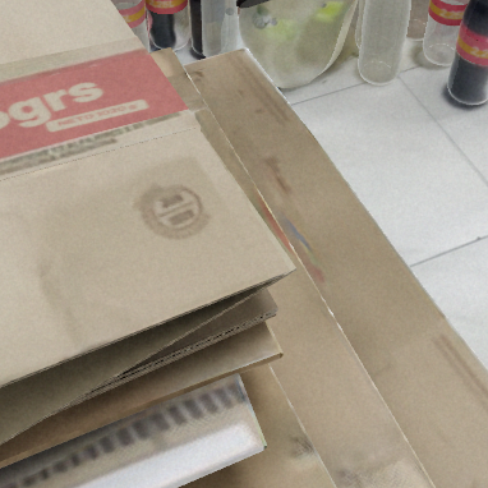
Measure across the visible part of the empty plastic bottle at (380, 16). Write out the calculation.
Real span: about 10.6 cm
Edge pixels: (362, 14), (408, 21)
Apparent span = sqrt((408 - 362)^2 + (21 - 14)^2) = 47 px
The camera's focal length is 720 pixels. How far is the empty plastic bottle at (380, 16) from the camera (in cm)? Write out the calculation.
Depth = focal length * real span / apparent span = 720 * 10.6 / 47 = 162.4 cm
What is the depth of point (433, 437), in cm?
48.8
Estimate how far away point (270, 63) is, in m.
1.676
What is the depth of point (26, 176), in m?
0.342
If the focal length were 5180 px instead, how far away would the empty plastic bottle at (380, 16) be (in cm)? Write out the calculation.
Depth = focal length * real span / apparent span = 5180 * 10.6 / 47 = 1168.3 cm
